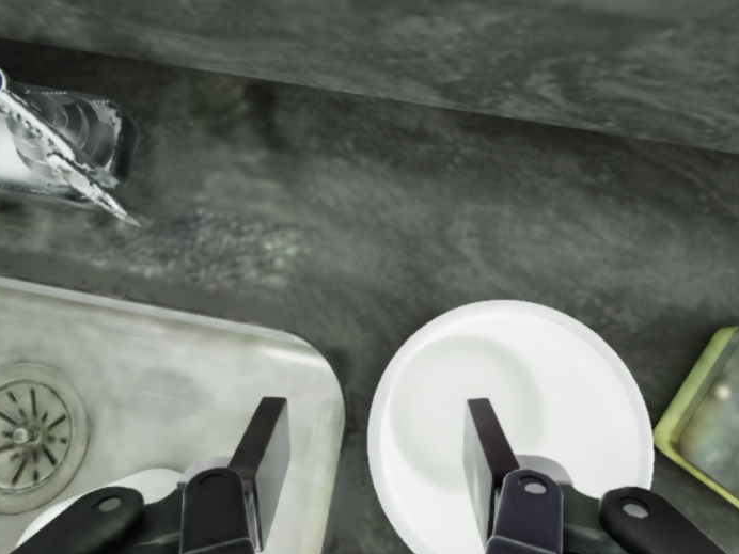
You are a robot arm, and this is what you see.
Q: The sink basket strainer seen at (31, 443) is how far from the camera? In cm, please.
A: It's about 38.7 centimetres away.
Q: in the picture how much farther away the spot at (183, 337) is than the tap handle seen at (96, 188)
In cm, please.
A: By about 24.4 centimetres.
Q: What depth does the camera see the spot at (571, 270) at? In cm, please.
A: Approximately 22.4 centimetres.
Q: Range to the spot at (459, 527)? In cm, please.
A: Around 15.5 centimetres.
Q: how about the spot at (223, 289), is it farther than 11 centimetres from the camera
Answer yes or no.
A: yes
